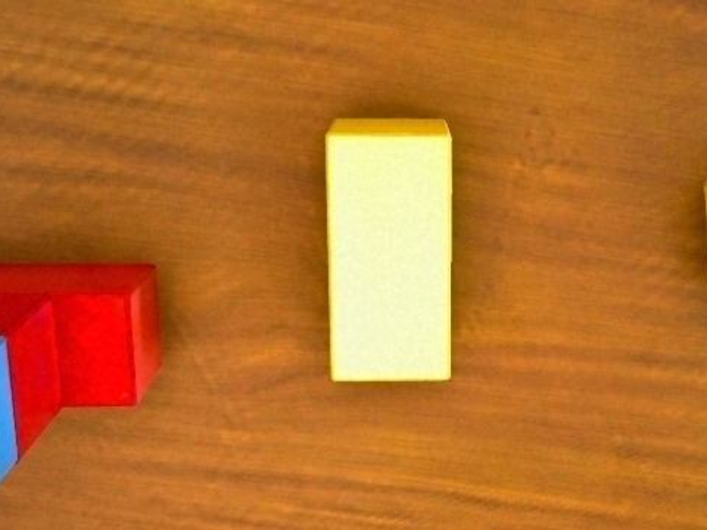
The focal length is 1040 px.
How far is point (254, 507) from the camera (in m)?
0.293
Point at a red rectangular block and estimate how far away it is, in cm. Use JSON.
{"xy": [106, 362], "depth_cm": 24.9}
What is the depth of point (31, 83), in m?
0.260
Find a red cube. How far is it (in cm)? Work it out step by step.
Pixel: (37, 317)
Endpoints: (21, 293), (35, 443)
Size in the image = √((35 − 21)² + (443 − 293)²) = 151 px
Real size ≈ 3.4 cm
Distance from the camera = focal length × real size / size in the image = 1040 × 3.4 / 151 = 23.4 cm
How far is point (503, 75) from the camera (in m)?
0.267
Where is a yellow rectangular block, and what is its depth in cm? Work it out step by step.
Pixel: (392, 262)
Endpoints: (388, 119), (388, 381)
Size in the image = 381 − 119 = 262 px
Real size ≈ 6.4 cm
Distance from the camera = focal length × real size / size in the image = 1040 × 6.4 / 262 = 25.4 cm
